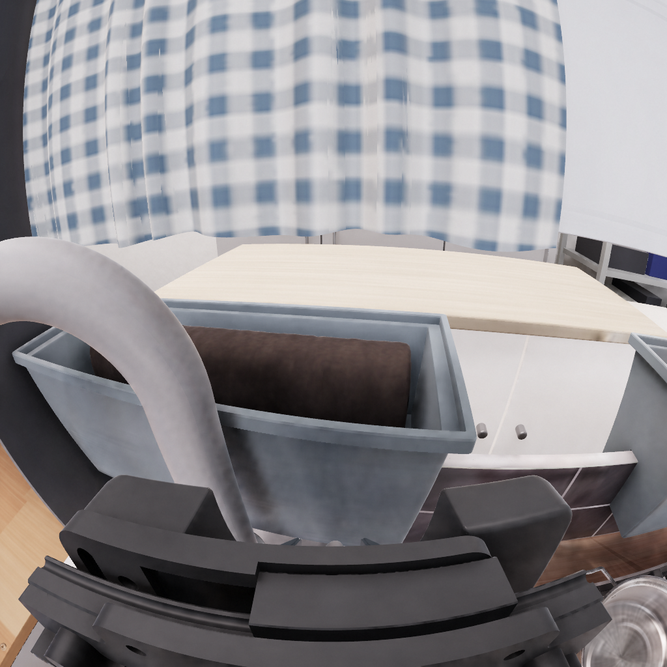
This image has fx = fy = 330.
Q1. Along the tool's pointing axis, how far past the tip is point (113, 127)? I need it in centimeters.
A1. It's 1.8 cm.

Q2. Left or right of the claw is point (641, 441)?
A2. For point (641, 441), it's right.

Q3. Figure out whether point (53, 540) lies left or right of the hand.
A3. Left, that's it.

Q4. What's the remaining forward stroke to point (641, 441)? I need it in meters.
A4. 0.015 m ahead.

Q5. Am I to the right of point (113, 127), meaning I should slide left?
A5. yes

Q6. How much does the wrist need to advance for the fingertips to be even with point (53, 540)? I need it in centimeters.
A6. Roughly 2.2 cm ahead of the tips.

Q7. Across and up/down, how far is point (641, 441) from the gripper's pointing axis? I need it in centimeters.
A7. Move the gripper 20.1 cm right and 2.5 cm up.

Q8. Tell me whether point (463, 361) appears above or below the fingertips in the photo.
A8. In the photo, point (463, 361) is above the fingertips.

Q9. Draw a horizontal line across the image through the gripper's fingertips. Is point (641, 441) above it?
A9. Yes.

